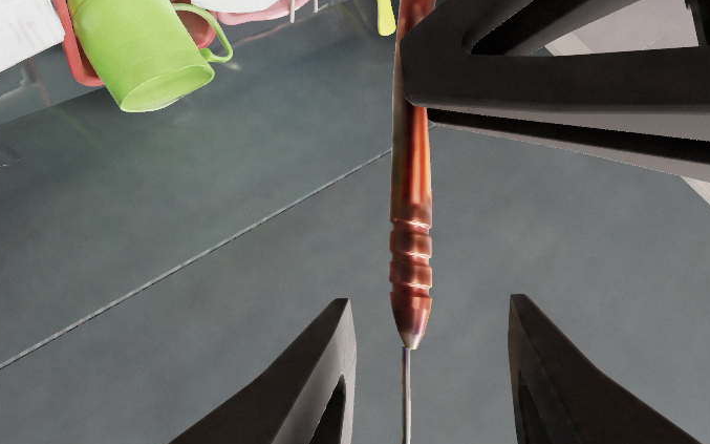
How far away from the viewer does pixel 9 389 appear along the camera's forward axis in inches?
17.81

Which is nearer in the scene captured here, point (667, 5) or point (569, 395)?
point (569, 395)

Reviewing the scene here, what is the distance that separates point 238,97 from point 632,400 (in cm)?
60.1

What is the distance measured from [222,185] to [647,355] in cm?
45.2

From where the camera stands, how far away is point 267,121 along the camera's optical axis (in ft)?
2.037

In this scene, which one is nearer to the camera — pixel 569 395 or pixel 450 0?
pixel 569 395

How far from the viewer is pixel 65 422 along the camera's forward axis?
1.467ft

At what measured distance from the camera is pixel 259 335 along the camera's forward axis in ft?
1.655

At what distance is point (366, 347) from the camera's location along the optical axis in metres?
0.515

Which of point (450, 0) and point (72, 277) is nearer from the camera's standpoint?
point (450, 0)

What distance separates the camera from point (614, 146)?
0.374 ft

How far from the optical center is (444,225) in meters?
0.597

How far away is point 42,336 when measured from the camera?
1.559 ft

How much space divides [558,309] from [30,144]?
514mm

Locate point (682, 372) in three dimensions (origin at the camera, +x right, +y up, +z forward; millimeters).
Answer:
(332, -152, 560)

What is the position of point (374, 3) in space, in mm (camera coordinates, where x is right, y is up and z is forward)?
(27, 275, 748)

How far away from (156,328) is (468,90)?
1.430 feet
